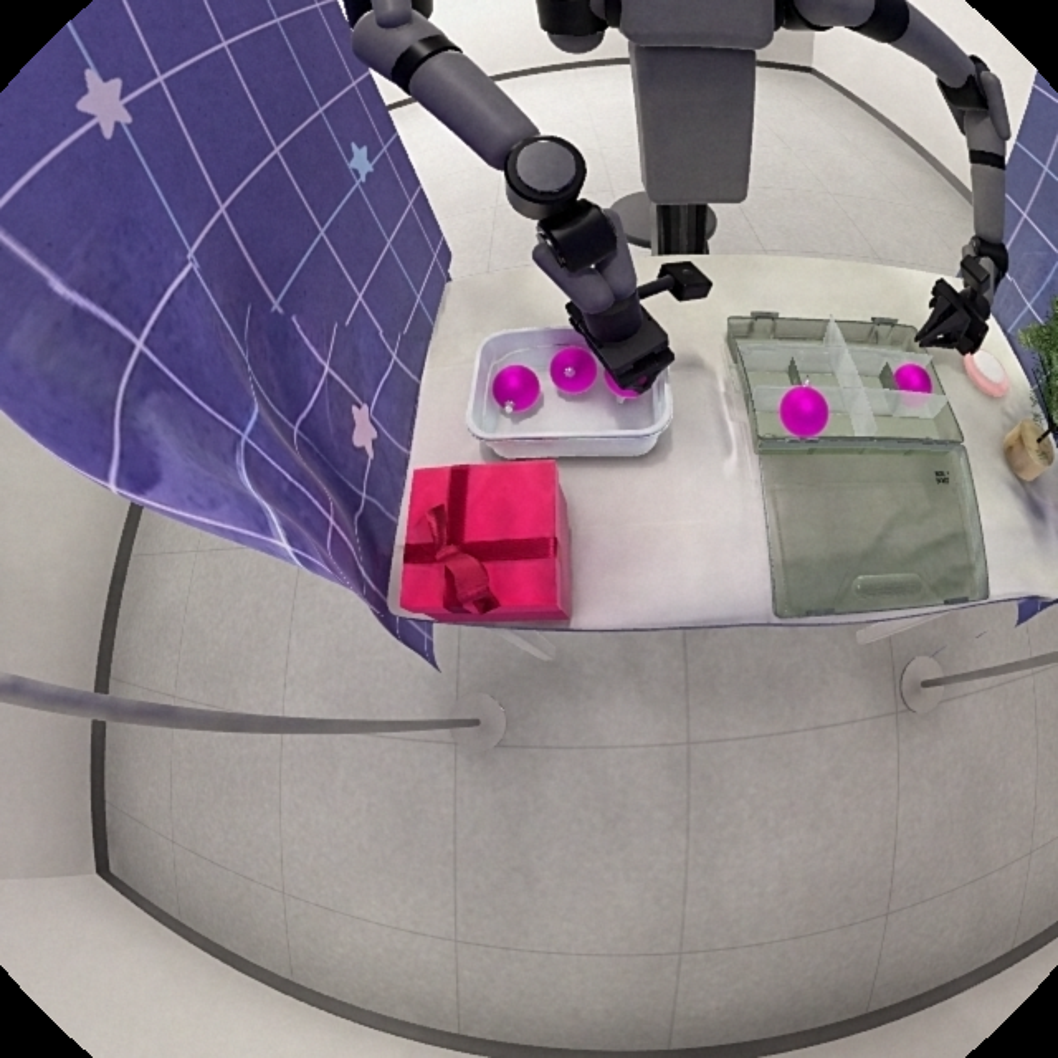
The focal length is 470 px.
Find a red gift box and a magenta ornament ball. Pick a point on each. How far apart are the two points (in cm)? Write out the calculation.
Red gift box: at (501, 546), depth ≈ 41.7 cm
Magenta ornament ball: at (807, 410), depth ≈ 42.6 cm
Offset in the image plane ≈ 34.6 cm
Depth offset = 42.6 - 41.7 = 0.9 cm
Straight-line distance = √(offset in the image plane² + depth offset²) = √(34.6² + 0.9²) = 34.6 cm
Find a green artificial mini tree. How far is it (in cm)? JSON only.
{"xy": [1032, 438], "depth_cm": 36.7}
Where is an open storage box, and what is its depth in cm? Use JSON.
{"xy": [857, 486], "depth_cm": 43.6}
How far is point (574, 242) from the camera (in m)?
0.331
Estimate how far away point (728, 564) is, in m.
0.459
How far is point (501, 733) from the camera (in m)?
1.138
